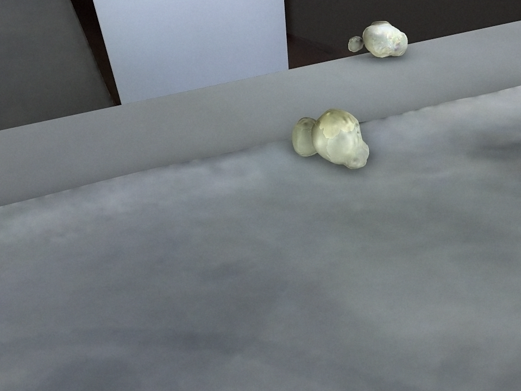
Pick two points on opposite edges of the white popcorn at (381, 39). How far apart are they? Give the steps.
Physical size ≈ 2.7 cm
Opposite edges: (350, 39), (407, 39)
Size in pixels = 407 − 350 = 57 px
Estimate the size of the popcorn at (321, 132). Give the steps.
Physical size ≈ 1.9 cm
Opposite edges: (294, 125), (367, 144)
Size in pixels = √((367 − 294)² + (144 − 125)²) = 75 px
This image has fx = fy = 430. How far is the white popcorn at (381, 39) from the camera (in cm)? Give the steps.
Depth = focal length × physical size ÷ size in pixels = 430 × 2.7 ÷ 57 = 20.4 cm
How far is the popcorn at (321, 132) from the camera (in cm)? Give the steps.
Depth = focal length × physical size ÷ size in pixels = 430 × 1.9 ÷ 75 = 10.9 cm
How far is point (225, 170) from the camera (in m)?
0.11
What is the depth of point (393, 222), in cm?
8.8
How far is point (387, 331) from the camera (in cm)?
6.4
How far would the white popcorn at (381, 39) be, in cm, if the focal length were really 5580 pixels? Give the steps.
Depth = focal length × physical size ÷ size in pixels = 5580 × 2.7 ÷ 57 = 264.3 cm
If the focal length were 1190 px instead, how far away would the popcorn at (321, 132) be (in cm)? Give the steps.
Depth = focal length × physical size ÷ size in pixels = 1190 × 1.9 ÷ 75 = 30.1 cm
